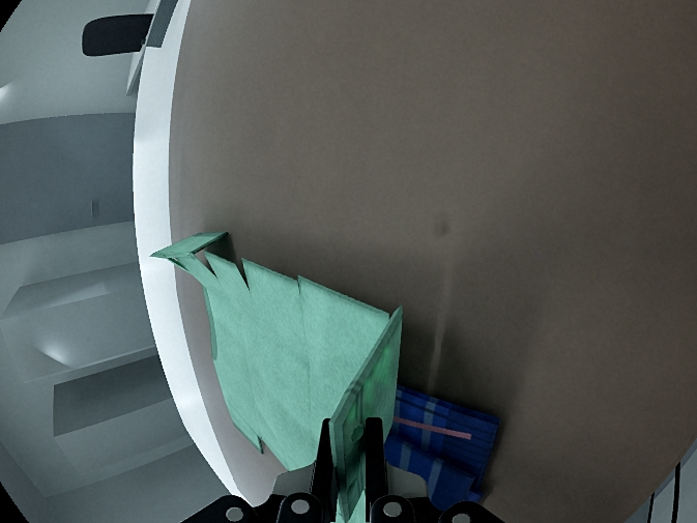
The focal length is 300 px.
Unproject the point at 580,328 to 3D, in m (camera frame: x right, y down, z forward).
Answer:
(0.110, 0.033, 0.108)

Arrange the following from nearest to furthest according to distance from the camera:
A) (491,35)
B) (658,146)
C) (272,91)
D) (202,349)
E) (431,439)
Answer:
(658,146)
(491,35)
(431,439)
(272,91)
(202,349)

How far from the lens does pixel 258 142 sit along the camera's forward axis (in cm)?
26.1

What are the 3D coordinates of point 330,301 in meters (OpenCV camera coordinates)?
(-0.011, 0.024, 0.175)

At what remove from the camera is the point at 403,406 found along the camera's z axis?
18.2 centimetres

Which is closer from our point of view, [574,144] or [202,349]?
[574,144]

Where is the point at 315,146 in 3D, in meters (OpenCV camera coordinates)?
(-0.025, -0.085, 0.208)

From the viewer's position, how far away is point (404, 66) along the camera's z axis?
146mm

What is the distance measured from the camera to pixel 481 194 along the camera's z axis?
5.27 inches

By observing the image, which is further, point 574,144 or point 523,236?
point 523,236

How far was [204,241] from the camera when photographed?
31.8cm

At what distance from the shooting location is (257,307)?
0.259 metres

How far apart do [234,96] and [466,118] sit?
27.3 centimetres

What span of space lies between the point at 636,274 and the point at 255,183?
0.300m

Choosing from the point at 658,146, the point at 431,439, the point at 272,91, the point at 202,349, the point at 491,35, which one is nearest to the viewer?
the point at 658,146

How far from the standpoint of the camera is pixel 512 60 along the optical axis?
105 millimetres

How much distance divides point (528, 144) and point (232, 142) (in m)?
0.296

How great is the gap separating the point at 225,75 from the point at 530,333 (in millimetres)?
406

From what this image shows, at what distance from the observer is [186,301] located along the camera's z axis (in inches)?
21.40

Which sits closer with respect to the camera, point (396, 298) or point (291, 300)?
point (396, 298)

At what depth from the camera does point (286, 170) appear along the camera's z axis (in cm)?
23.7

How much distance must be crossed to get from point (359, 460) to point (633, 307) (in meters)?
0.136

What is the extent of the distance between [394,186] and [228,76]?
283mm
